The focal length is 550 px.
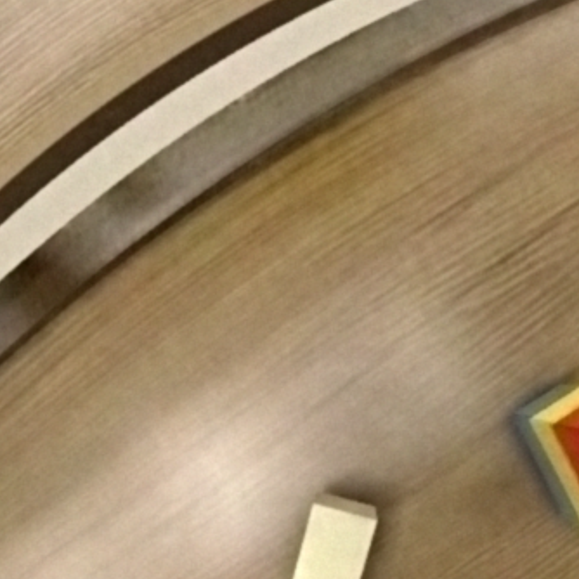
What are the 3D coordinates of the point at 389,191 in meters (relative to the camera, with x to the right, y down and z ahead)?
(0.049, -0.050, 0.275)

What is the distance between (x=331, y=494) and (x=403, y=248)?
0.413ft

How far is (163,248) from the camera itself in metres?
0.284

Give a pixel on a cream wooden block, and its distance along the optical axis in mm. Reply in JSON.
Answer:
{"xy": [326, 548], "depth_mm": 221}

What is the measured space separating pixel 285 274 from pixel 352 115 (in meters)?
0.093

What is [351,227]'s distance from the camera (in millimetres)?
274

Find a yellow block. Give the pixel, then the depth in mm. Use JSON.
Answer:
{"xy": [550, 437], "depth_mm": 197}

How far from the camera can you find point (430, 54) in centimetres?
28.7

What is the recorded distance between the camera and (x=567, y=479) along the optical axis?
0.198 m

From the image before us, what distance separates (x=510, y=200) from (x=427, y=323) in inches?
3.12

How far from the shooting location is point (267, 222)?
280 millimetres

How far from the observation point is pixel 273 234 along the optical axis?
278 millimetres

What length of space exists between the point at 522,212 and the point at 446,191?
4.1cm

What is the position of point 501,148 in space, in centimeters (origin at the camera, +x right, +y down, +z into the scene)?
(11.0, -7.8, 27.3)

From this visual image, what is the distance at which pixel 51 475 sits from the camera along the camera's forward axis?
27.1 centimetres

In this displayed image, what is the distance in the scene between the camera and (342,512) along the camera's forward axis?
223mm
